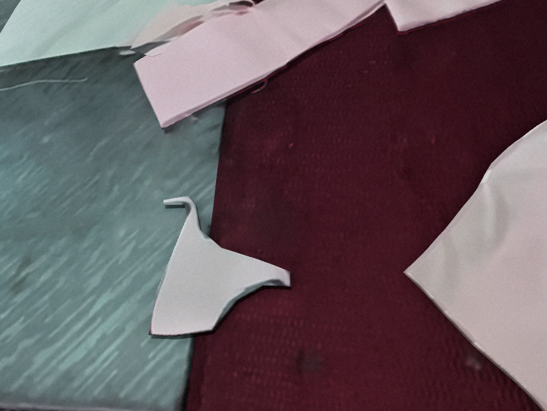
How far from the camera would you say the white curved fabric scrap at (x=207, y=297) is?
10.4 in.
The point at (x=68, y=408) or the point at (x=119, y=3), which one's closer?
The point at (x=68, y=408).
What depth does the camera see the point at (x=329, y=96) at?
12.1 in.
